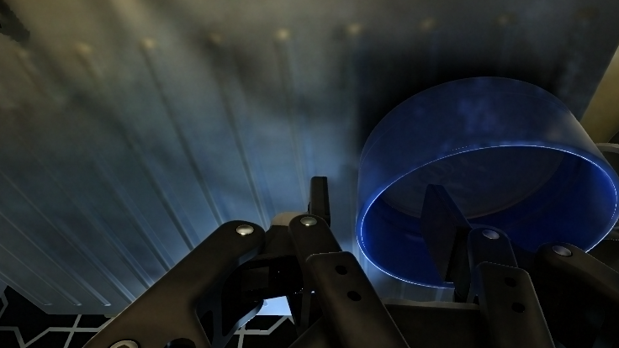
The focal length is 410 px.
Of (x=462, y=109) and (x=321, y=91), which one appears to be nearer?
(x=462, y=109)

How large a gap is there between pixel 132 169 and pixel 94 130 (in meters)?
0.030

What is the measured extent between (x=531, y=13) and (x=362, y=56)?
0.065 m

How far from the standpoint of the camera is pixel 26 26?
17.1 cm

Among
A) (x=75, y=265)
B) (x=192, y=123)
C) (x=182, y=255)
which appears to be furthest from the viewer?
(x=75, y=265)

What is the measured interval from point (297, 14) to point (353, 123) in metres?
0.059

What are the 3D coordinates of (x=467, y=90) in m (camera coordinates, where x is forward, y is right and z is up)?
(0.162, 0.063, 0.033)

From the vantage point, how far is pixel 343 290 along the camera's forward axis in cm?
8.8

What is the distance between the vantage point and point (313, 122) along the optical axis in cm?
20.0

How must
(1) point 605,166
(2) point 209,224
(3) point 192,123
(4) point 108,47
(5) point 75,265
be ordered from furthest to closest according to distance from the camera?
(5) point 75,265, (2) point 209,224, (3) point 192,123, (4) point 108,47, (1) point 605,166

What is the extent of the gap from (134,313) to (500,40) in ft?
0.522

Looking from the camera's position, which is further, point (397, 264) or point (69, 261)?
point (69, 261)

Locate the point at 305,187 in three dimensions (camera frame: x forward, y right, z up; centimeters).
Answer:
(23.5, -0.2, -0.8)

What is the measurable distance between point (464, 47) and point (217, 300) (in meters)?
0.136

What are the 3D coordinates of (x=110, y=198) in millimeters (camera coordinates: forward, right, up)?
(254, -122, -15)

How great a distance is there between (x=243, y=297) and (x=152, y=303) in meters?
0.035

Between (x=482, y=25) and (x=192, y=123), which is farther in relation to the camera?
(x=192, y=123)

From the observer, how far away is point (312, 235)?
115mm

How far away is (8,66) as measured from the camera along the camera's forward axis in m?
0.186

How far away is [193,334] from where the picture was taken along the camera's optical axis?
0.080 metres

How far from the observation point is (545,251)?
0.117m

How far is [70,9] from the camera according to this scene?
0.541ft

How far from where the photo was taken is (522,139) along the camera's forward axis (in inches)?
5.42
